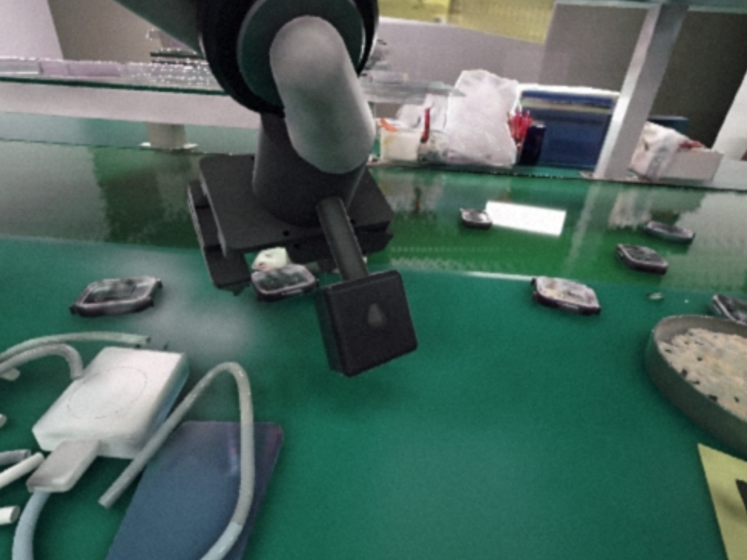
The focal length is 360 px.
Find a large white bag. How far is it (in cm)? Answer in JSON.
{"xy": [491, 103], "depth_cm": 71.8}
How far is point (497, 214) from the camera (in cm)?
49.8
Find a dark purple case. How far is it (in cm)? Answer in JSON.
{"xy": [278, 286], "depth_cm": 28.4}
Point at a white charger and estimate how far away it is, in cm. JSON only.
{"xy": [117, 408], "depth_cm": 17.1}
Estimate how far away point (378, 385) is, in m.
0.212
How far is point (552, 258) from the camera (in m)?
0.382
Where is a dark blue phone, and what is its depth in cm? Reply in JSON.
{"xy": [174, 533], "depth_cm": 13.7}
